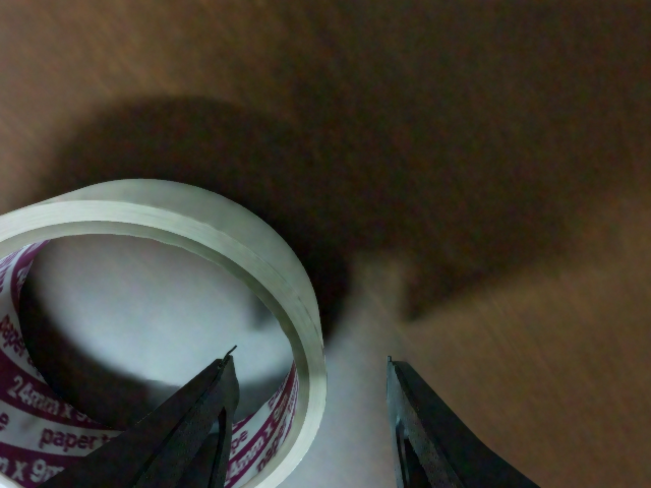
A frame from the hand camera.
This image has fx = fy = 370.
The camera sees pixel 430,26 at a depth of 8.6 centimetres.
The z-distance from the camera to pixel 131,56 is 8.3 centimetres.
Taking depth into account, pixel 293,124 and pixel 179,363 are 7.7 centimetres apart.
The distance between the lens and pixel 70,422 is 10.7 centimetres.
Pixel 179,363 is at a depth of 11.0 centimetres.
